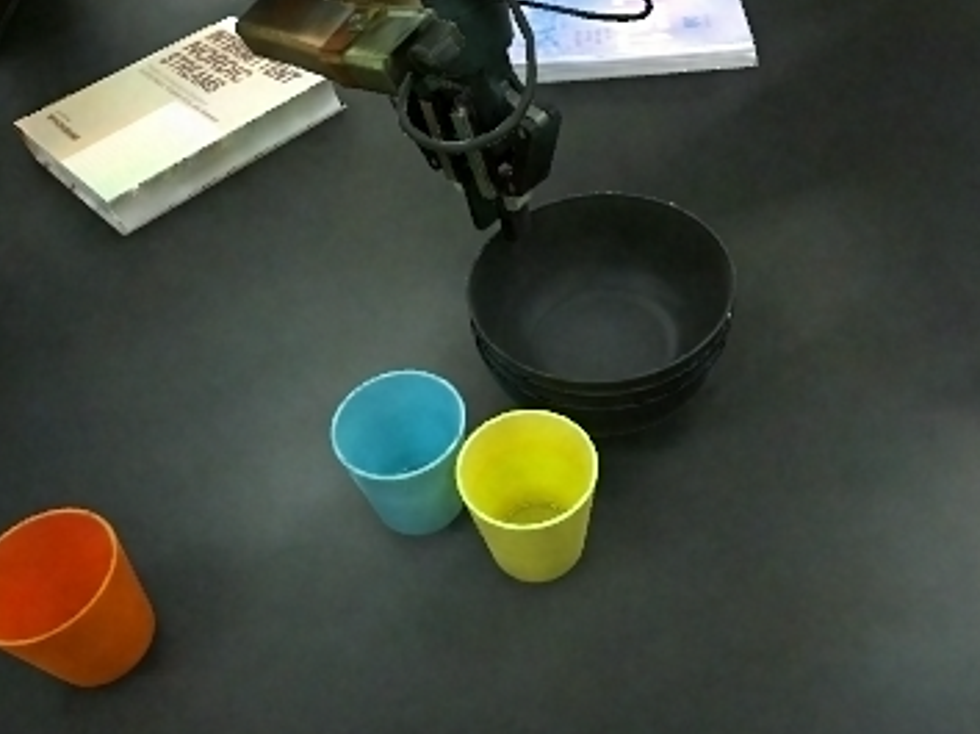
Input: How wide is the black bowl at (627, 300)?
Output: 0.173 metres or so.
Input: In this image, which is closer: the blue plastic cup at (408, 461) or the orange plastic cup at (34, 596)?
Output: The nearer one is the orange plastic cup.
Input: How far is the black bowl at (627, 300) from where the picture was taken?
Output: Estimated at 0.639 metres.
